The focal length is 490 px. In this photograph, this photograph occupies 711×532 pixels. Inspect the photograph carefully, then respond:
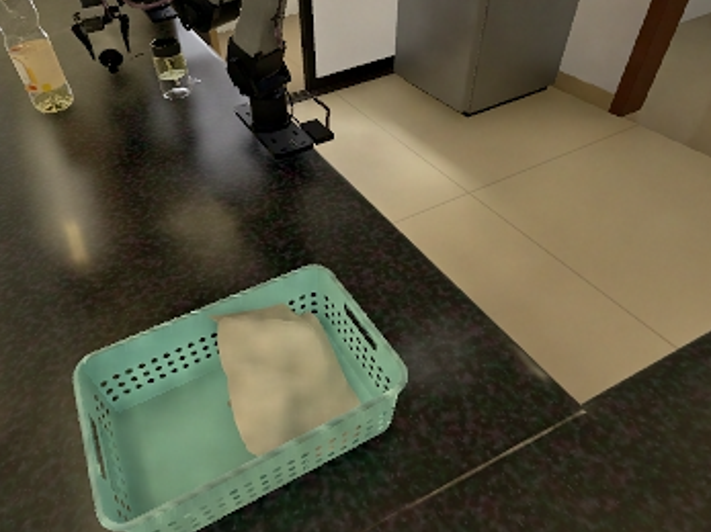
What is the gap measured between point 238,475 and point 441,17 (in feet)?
8.045

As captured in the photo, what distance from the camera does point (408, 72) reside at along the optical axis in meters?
2.735

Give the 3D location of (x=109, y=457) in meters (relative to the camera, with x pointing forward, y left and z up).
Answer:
(0.399, 0.212, -0.166)

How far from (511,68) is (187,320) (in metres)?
2.459

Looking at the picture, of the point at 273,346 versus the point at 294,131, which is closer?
the point at 273,346

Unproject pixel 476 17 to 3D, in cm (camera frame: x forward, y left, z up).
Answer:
(219.7, -51.5, 107.5)

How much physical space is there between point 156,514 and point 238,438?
0.137 metres

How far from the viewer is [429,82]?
2.621 m

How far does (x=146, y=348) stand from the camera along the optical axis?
1.481 ft

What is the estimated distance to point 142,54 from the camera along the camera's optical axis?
1.169 m

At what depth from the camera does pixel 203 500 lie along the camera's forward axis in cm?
36.1

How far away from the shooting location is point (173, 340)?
464mm

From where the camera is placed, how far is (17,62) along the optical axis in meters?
0.874

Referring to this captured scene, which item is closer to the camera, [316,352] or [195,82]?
[316,352]

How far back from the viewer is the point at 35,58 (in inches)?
34.50

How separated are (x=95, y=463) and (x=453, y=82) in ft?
8.026

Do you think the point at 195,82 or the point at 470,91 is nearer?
the point at 195,82
